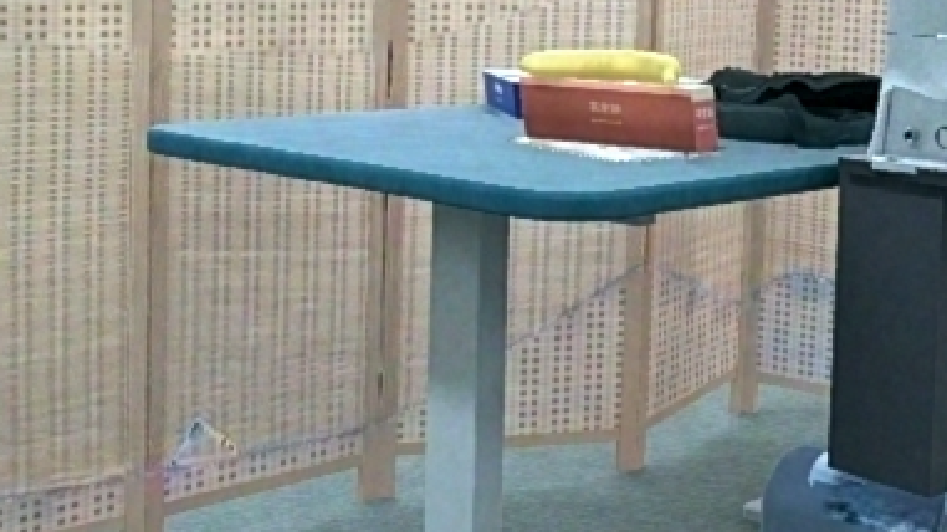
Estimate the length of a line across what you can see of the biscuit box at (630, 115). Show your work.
Physical span ~ 23.2 cm
Endpoints: (522, 109), (715, 120)
Span in pixels = sqrt((715 - 522)**2 + (120 - 109)**2) = 193 px
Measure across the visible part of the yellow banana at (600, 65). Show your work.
Physical span ~ 18.9 cm
Endpoints: (519, 60), (680, 70)
Span in pixels = sqrt((680 - 519)**2 + (70 - 60)**2) = 161 px
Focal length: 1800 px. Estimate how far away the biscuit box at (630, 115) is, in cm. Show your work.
Distance from the camera = focal length * physical span / span in pixels = 1800 * 23.2 / 193 = 216.4 cm
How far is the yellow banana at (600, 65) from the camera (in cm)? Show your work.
Distance from the camera = focal length * physical span / span in pixels = 1800 * 18.9 / 161 = 211.3 cm
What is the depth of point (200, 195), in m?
2.753
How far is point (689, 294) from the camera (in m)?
3.471
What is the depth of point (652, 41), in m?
3.244
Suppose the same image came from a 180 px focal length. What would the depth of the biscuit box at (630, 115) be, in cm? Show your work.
Distance from the camera = focal length * physical span / span in pixels = 180 * 23.2 / 193 = 21.6 cm
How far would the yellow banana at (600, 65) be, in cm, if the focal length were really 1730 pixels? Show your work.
Distance from the camera = focal length * physical span / span in pixels = 1730 * 18.9 / 161 = 203.1 cm
